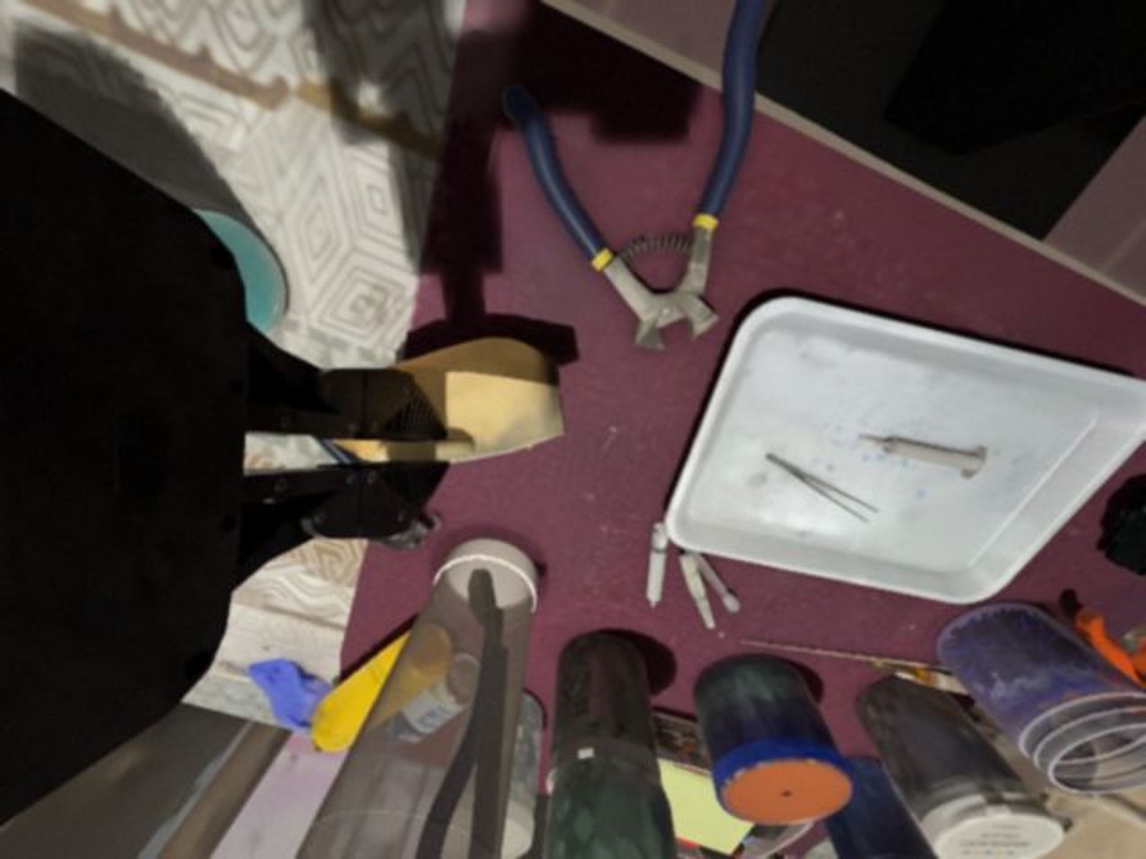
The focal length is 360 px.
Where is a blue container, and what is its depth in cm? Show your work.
Pixel: (774, 716)
Edge pixels: (711, 771), (821, 715)
Size in the image = sqrt((821 - 711)^2 + (771 - 715)^2) = 123 px
Physical size ≈ 12.2 cm
Depth = focal length * physical size / size in the image = 360 * 12.2 / 123 = 35.7 cm
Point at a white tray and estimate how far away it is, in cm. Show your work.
Pixel: (1078, 426)
Edge pixels: (703, 413), (1081, 504)
Size in the image = sqrt((1081 - 703)^2 + (504 - 413)^2) = 389 px
Physical size ≈ 31.2 cm
Depth = focal length * physical size / size in the image = 360 * 31.2 / 389 = 28.9 cm
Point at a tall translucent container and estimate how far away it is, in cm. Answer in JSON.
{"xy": [480, 603], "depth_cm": 28.3}
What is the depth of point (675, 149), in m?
0.225
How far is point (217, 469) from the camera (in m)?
0.063
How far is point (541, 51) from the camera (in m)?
0.209
